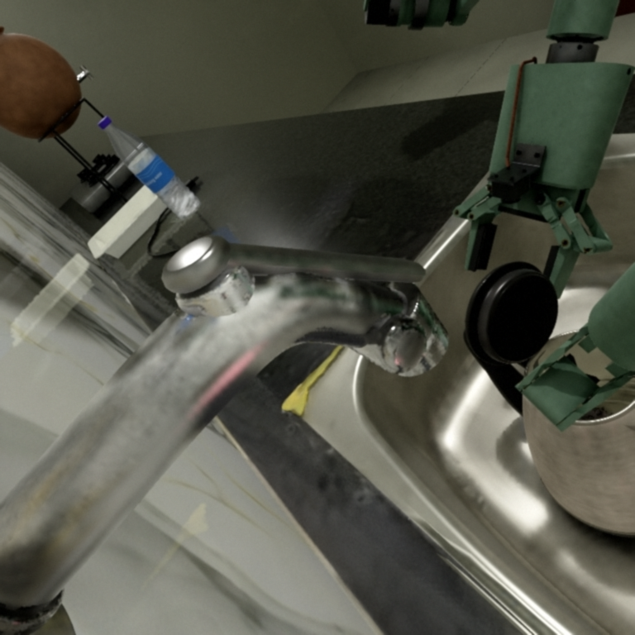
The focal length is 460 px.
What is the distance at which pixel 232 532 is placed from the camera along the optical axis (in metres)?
0.30

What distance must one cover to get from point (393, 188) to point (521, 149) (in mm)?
309

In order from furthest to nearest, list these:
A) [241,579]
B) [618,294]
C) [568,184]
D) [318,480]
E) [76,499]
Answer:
1. [318,480]
2. [568,184]
3. [241,579]
4. [618,294]
5. [76,499]

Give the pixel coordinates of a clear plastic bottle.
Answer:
(167, 182)

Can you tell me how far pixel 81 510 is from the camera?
10.0cm

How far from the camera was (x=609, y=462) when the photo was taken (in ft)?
1.16

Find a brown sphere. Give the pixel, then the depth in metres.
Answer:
(27,92), 1.430 metres

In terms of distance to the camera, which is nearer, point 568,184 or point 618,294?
point 618,294

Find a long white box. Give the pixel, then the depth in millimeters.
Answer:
[144,215], 1348 millimeters

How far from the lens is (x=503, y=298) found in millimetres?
347

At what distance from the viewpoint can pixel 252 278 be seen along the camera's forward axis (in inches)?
4.43

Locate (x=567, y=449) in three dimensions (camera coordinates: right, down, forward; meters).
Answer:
(0.201, 0.106, 0.367)

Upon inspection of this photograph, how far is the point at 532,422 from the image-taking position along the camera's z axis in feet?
1.29

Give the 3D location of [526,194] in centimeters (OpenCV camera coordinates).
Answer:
(19.3, -11.3, 42.2)

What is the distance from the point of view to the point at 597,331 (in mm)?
209

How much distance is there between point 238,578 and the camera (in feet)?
0.81

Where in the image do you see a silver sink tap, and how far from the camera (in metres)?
(206, 253), 0.104 metres

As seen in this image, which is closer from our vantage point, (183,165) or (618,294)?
(618,294)

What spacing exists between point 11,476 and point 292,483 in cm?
31.8

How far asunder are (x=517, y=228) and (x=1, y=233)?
69.9 cm

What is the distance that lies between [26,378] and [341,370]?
1.075 ft
